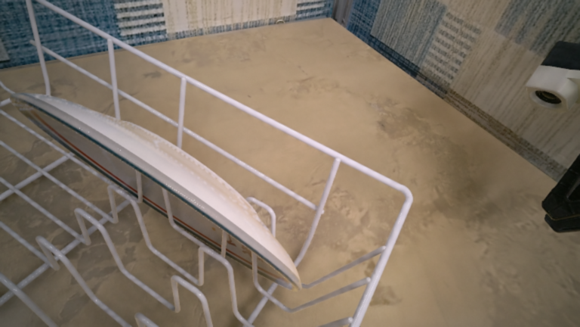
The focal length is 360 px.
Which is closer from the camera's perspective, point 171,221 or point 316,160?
point 171,221

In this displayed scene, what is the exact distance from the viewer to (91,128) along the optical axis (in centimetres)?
14.1

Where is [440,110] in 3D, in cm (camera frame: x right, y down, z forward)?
(22.3, -7.8, 52.7)

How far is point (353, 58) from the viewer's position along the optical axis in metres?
0.592

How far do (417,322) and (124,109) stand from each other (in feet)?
1.253

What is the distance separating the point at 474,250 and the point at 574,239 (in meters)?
0.131

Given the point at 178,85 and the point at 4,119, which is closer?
the point at 4,119

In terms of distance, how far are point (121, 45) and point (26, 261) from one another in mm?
193

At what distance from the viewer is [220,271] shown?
304 millimetres

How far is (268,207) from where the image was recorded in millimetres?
249

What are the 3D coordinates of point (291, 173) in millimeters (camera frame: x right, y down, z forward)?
(1, 11, 394)

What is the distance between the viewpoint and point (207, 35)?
0.566 m

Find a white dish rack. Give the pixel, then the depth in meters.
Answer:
[373, 283], 0.191 meters

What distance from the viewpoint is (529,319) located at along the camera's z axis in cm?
31.8

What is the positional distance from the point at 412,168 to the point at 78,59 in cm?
45.5

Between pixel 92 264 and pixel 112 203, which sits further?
pixel 92 264

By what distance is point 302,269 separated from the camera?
318 mm

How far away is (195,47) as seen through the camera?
53.8cm
